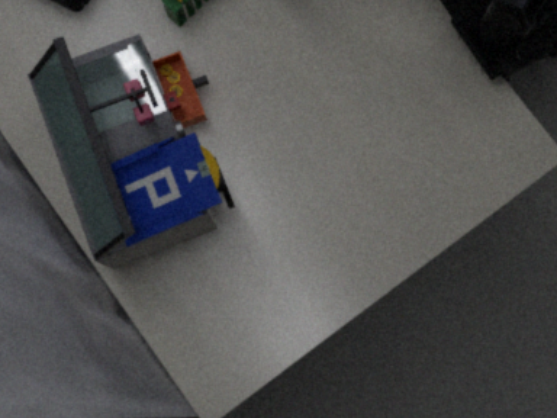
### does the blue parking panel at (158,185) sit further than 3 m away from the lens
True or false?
False.

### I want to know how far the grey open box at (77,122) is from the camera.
1.13 m.

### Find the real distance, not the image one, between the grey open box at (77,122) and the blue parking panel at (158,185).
0.14 m.

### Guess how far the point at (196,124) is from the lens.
1.32 m.

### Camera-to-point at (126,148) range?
1.18 m.

